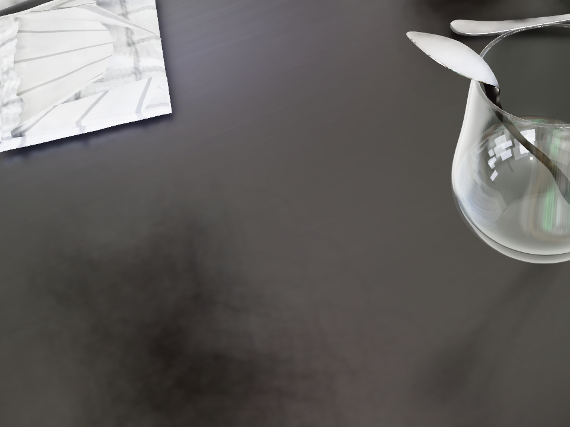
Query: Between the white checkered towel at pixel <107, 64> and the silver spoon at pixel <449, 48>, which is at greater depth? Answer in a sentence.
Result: Of the white checkered towel at pixel <107, 64> and the silver spoon at pixel <449, 48>, the camera is farther from the white checkered towel.
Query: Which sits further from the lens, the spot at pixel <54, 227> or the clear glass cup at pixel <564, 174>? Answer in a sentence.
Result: Between the clear glass cup at pixel <564, 174> and the spot at pixel <54, 227>, the object deeper in the scene is the spot at pixel <54, 227>.
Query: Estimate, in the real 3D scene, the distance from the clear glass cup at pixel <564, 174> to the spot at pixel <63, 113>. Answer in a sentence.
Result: distance from the clear glass cup at pixel <564, 174> to the spot at pixel <63, 113> is roughly 32.6cm
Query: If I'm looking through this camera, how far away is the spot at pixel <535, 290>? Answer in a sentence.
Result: Seen from the camera, the spot at pixel <535, 290> lies at a depth of 47.5cm.
